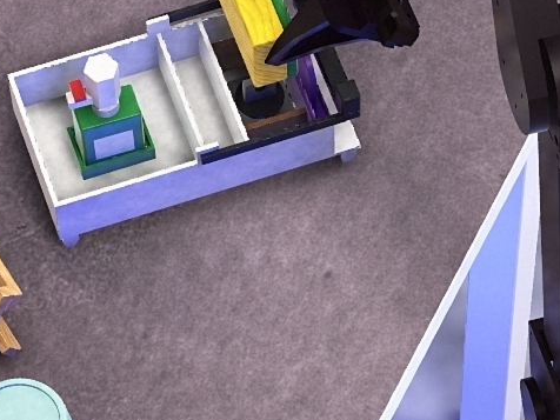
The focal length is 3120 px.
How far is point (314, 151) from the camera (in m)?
1.87
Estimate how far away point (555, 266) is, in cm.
159.3
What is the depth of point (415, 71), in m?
1.93
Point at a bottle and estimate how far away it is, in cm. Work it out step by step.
Position in the image: (114, 112)
Opposite edges: (73, 115), (136, 96)
Apparent size = √((136 − 73)² + (115 − 96)²) = 66 px
Real size ≈ 3.9 cm
Depth = focal length × real size / apparent size = 3120 × 3.9 / 66 = 184.4 cm
